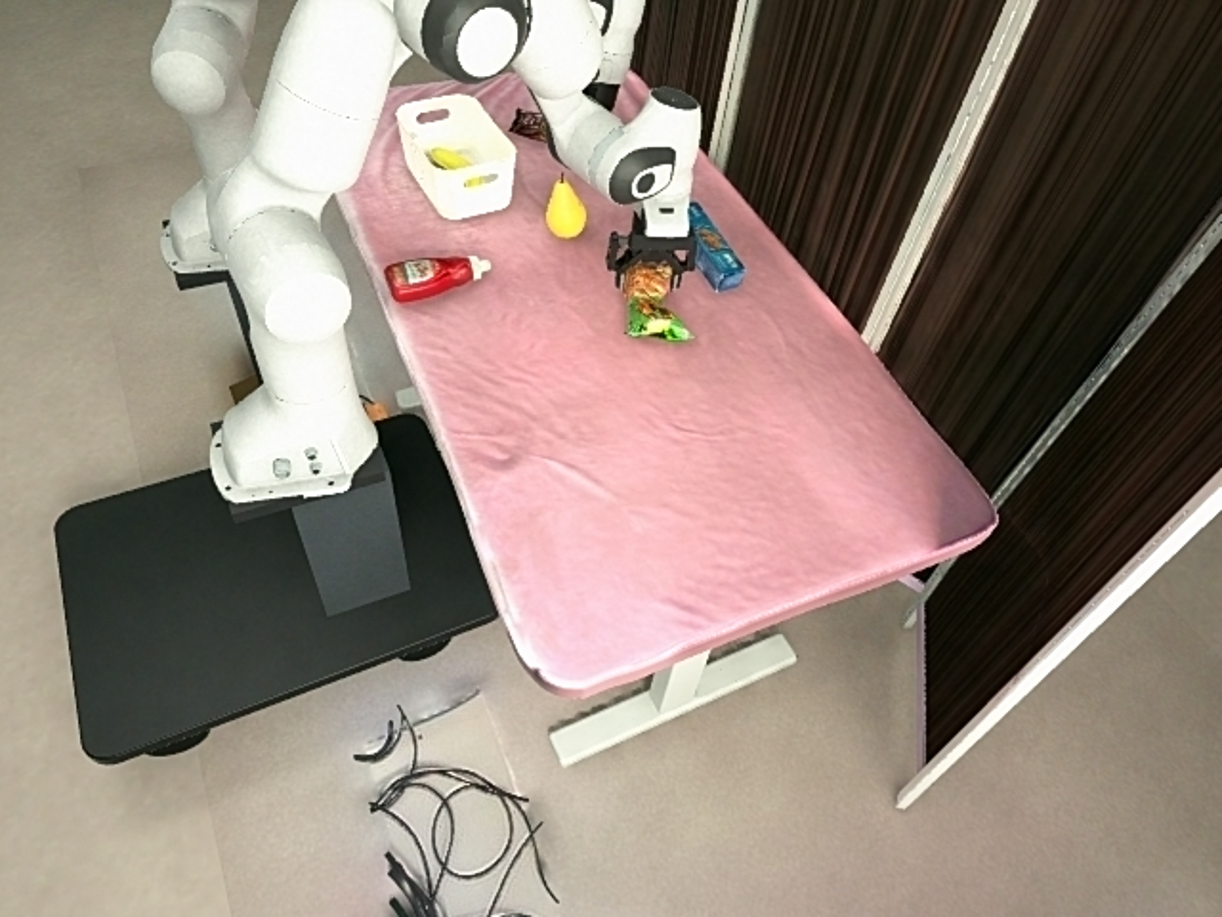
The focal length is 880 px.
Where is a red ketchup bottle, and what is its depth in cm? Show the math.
Position in the image: (419, 283)
Edge pixels: (387, 285), (473, 268)
Span in pixels = √((473 − 387)² + (285 − 268)²) = 88 px
Physical span ≈ 14.5 cm
Depth = focal length × physical span ÷ span in pixels = 880 × 14.5 ÷ 88 = 145.0 cm
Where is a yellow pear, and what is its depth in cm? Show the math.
Position in the image: (560, 211)
Edge pixels: (551, 193), (578, 234)
Span in pixels = √((578 − 551)² + (234 − 193)²) = 49 px
Physical span ≈ 8.5 cm
Depth = focal length × physical span ÷ span in pixels = 880 × 8.5 ÷ 49 = 152.7 cm
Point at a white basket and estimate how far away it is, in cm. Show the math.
Position in the image: (478, 142)
Edge pixels: (408, 166), (511, 143)
Span in pixels = √((511 − 408)² + (166 − 143)²) = 106 px
Physical span ≈ 20.8 cm
Depth = focal length × physical span ÷ span in pixels = 880 × 20.8 ÷ 106 = 172.7 cm
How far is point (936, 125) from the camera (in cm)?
136.7
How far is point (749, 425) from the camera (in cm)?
135.5
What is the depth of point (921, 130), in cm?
139.8
